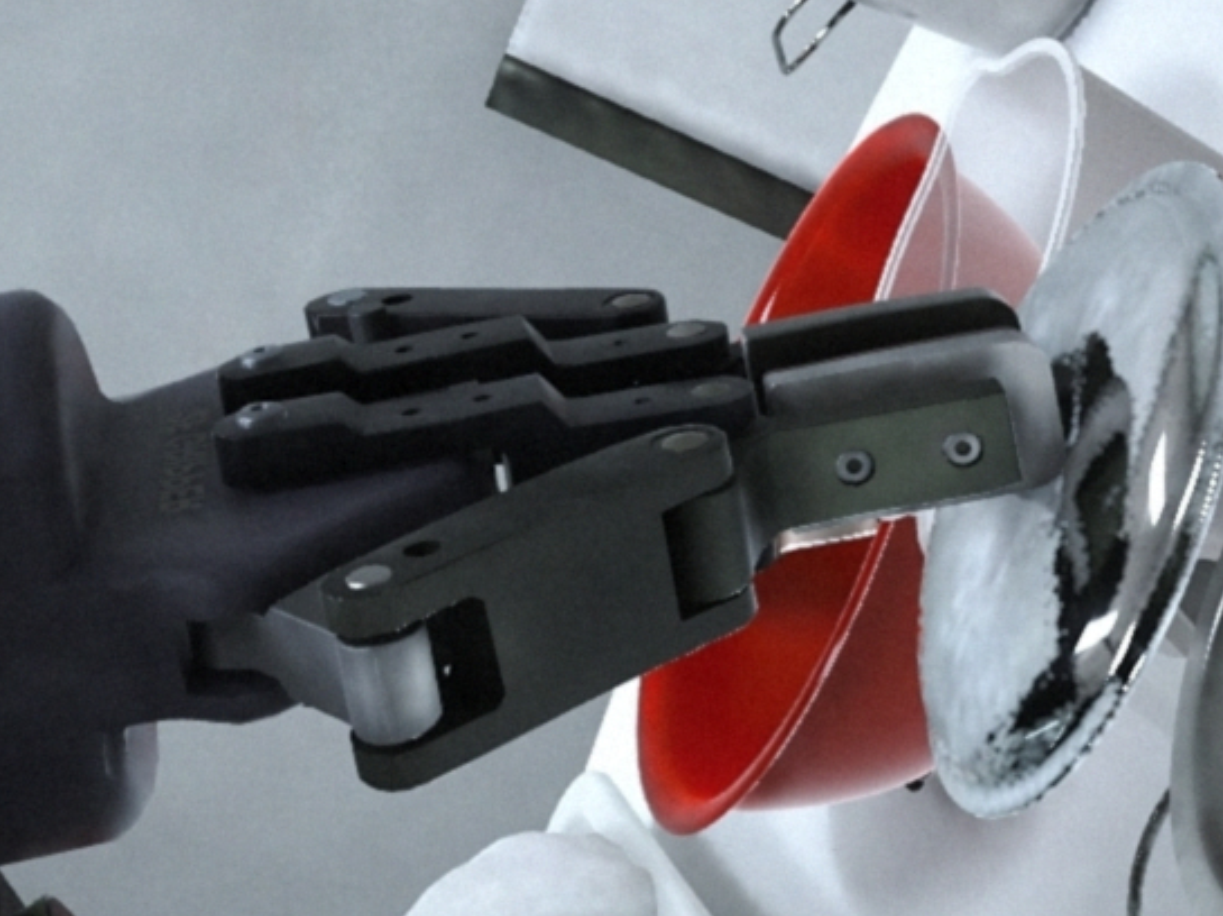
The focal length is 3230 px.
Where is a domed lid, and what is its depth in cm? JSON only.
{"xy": [1152, 371], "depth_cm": 41.0}
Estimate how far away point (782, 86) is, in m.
1.385
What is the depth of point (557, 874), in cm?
78.4
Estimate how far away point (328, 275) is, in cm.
151.3
